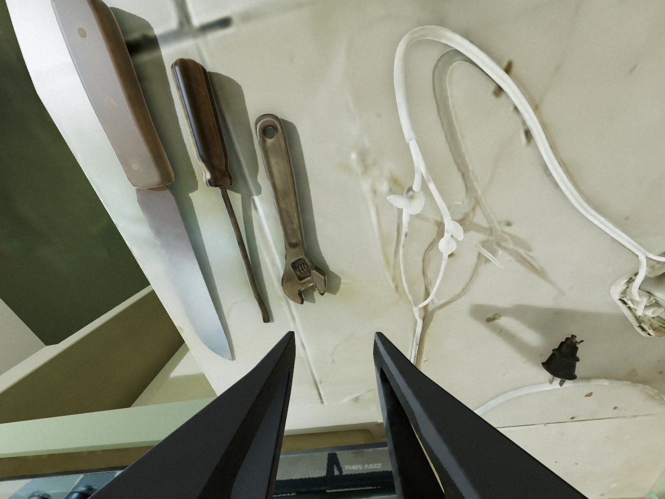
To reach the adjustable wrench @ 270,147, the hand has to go left.
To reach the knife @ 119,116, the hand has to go left.
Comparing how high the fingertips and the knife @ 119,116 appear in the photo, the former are lower.
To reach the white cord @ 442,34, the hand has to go right.
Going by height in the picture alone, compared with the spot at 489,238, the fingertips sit lower.
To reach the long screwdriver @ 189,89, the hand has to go left.
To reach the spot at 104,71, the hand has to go left.
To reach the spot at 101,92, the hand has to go left.
